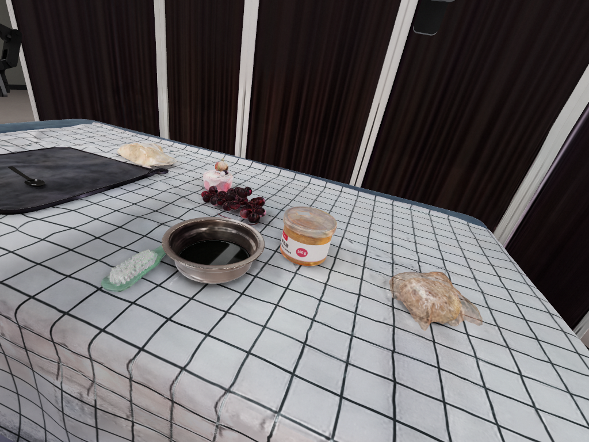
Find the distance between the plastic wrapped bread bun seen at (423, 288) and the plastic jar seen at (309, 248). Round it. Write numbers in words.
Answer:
seventeen centimetres
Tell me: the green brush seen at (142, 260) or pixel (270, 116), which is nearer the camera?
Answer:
the green brush seen at (142, 260)
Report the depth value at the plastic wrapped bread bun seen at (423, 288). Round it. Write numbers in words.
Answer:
thirty-seven centimetres
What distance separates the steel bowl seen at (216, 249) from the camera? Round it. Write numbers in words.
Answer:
forty-one centimetres
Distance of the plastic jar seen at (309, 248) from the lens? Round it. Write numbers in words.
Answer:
forty-one centimetres
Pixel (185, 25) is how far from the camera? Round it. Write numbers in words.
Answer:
one hundred ten centimetres
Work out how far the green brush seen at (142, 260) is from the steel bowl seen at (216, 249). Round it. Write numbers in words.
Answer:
ten centimetres
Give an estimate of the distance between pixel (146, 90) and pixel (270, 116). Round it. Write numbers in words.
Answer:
sixty-five centimetres
